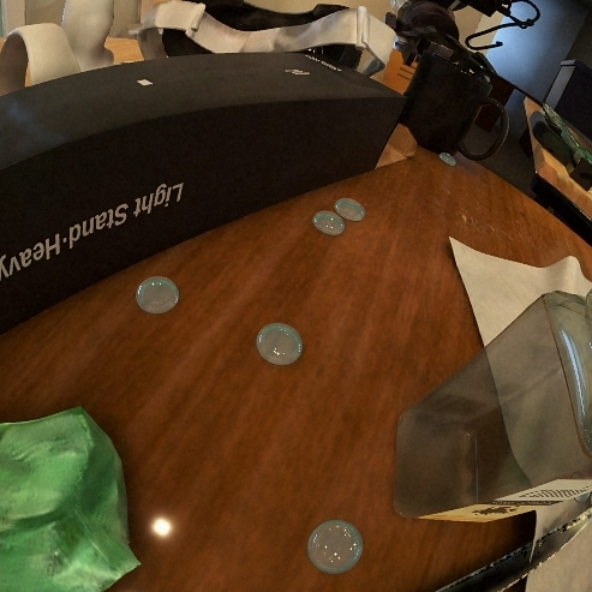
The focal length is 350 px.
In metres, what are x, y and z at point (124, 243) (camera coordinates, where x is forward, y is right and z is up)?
(0.130, -0.070, 0.022)

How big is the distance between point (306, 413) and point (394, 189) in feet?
0.626

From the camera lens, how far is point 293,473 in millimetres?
107

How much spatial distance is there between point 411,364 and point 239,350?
7.6 cm

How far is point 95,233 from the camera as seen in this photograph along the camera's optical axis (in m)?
0.115

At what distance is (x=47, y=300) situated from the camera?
4.54 inches

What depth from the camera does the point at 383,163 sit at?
270mm

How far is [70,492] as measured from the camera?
0.210 ft

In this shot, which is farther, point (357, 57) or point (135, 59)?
point (135, 59)

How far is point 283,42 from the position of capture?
233 millimetres

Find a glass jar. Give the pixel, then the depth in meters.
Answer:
(566,384), 0.054 meters

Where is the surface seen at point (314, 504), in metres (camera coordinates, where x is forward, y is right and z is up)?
(0.102, 0.007, -0.069)

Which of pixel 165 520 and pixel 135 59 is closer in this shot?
pixel 165 520

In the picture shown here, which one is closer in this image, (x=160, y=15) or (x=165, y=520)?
(x=165, y=520)

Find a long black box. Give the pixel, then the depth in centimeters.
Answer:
(235, 143), 13.6 centimeters

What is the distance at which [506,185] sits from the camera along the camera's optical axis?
0.353m

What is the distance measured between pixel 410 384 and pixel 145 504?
0.373ft

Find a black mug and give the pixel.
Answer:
(438,83)

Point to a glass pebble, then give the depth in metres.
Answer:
(282, 336), 0.131 metres

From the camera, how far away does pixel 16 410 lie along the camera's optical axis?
3.58 inches

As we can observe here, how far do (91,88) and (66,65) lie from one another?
0.053 metres
